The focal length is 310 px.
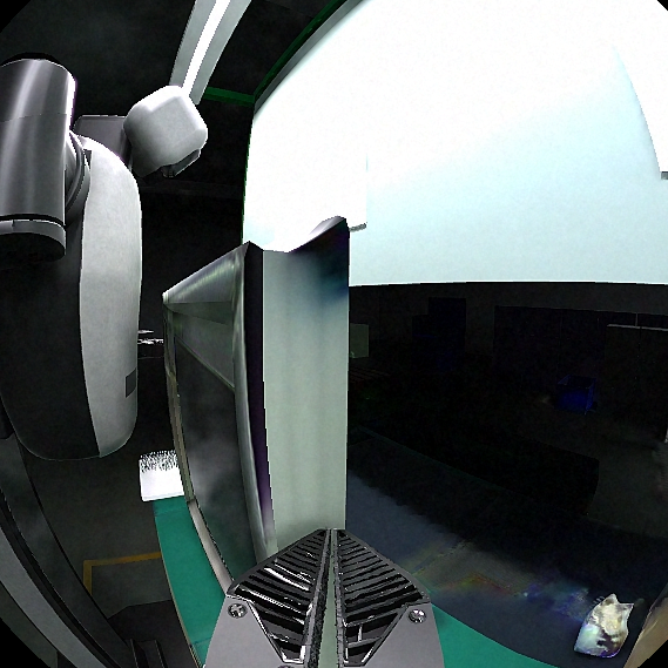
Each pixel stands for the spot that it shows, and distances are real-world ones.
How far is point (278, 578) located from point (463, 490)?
0.776m

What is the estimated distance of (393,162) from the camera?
1.115ft

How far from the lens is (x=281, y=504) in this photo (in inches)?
4.34

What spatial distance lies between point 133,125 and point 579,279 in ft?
1.571

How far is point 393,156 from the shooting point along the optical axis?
33.9cm

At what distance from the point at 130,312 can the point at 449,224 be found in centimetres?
35.2

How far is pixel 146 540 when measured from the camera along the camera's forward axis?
113.9 centimetres

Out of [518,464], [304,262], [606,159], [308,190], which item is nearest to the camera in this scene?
[304,262]

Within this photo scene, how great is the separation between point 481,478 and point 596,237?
770 millimetres

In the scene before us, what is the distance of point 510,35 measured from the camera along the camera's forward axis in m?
0.174

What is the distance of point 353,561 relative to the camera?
3.32 inches

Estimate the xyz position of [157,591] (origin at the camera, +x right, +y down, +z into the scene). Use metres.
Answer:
(-0.752, 1.088, 0.847)

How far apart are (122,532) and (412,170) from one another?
192.4 centimetres

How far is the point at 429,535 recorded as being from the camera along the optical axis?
0.533 m

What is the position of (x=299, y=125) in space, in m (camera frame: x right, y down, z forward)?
(-0.073, -0.426, 0.534)

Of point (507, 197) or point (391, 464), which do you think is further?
point (391, 464)

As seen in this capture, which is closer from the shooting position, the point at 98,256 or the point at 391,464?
the point at 98,256

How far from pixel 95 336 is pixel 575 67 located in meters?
0.500

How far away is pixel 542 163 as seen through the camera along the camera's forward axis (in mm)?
194

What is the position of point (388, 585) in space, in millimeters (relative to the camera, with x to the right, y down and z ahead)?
(15, 76, 71)

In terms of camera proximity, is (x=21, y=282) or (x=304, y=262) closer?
(x=304, y=262)

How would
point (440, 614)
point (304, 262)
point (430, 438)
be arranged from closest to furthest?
point (304, 262), point (440, 614), point (430, 438)

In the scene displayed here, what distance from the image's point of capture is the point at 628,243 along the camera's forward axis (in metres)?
0.147
